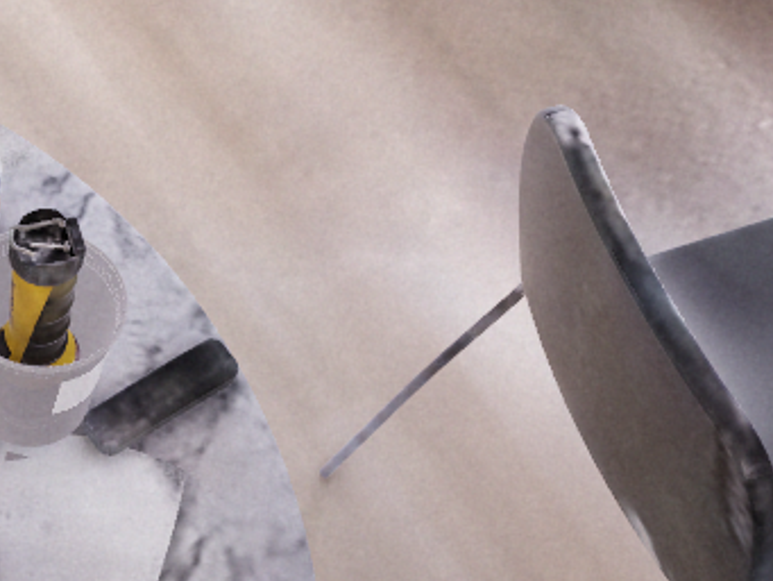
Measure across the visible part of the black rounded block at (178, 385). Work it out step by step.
True size: about 12.6 cm
Edge pixels: (91, 439), (231, 353)
Size in the image = sqrt((231 - 91)^2 + (439 - 353)^2) = 164 px
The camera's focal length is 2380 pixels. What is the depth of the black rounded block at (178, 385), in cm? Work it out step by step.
Distance = focal length * true size / size in the image = 2380 * 12.6 / 164 = 182.9 cm
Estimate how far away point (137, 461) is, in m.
1.734
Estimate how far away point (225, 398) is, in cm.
178.0
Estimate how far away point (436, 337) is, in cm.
270.9
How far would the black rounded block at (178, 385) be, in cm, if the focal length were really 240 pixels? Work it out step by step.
Distance = focal length * true size / size in the image = 240 * 12.6 / 164 = 18.4 cm
